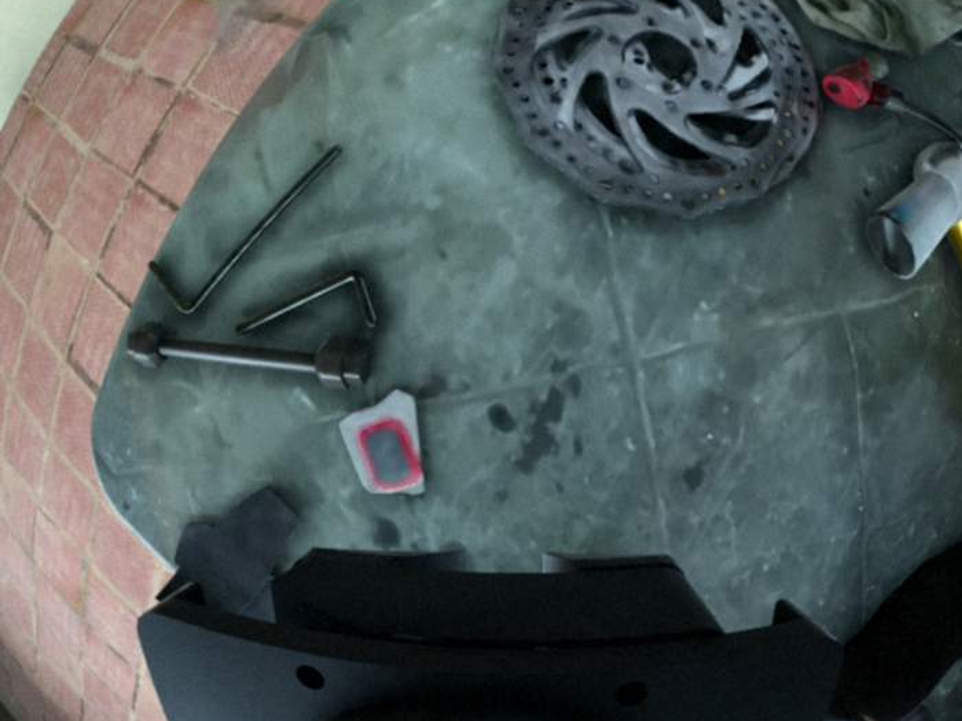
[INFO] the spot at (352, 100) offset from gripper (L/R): Left 7.4 cm.
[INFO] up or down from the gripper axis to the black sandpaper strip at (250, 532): Down.
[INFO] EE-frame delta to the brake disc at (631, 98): Right 5.4 cm; up 18.6 cm; forward 4.4 cm.
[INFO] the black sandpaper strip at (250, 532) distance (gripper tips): 13.4 cm.
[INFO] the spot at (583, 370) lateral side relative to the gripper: Right.
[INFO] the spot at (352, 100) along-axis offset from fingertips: 4.6 cm.
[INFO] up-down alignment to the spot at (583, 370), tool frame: Up 6.5 cm.
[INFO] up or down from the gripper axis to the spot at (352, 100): Up.
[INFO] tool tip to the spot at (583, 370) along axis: 5.5 cm.
